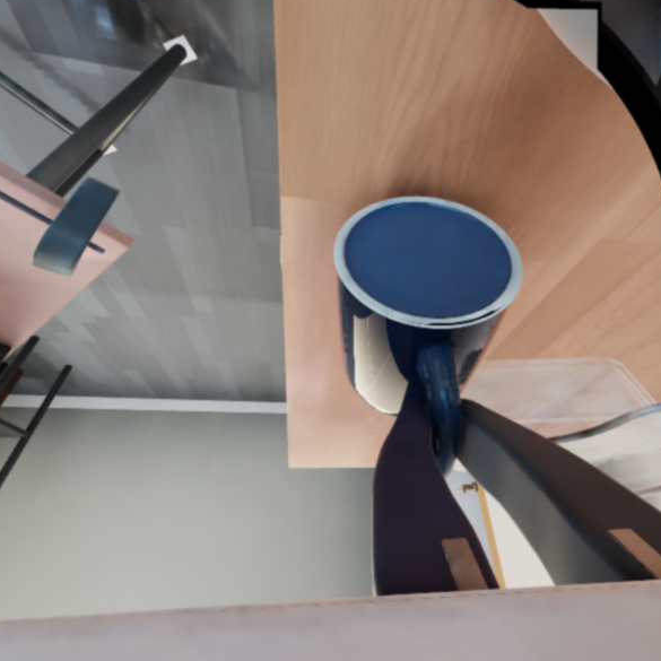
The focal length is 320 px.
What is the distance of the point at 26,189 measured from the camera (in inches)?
13.98

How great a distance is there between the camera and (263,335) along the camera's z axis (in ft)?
6.709

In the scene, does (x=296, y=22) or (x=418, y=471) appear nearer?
(x=418, y=471)

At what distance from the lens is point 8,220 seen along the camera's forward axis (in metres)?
0.388

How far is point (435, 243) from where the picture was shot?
14.2 cm

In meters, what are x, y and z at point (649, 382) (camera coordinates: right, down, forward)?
(0.399, 0.062, 0.361)

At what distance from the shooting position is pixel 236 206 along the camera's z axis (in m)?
1.244

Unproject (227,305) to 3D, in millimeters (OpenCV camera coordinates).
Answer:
(-523, -164, 1802)

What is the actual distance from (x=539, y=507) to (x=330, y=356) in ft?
0.828

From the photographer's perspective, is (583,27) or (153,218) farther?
(153,218)

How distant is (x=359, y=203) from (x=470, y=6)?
9.4 centimetres

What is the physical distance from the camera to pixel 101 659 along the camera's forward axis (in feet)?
0.149

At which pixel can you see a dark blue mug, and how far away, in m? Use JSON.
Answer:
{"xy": [397, 320], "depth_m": 0.117}

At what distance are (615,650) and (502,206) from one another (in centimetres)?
18.1

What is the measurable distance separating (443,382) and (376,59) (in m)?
0.129

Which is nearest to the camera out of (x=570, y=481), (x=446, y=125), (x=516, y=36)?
(x=570, y=481)

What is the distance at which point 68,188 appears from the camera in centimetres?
88.8

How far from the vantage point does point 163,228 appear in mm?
1367
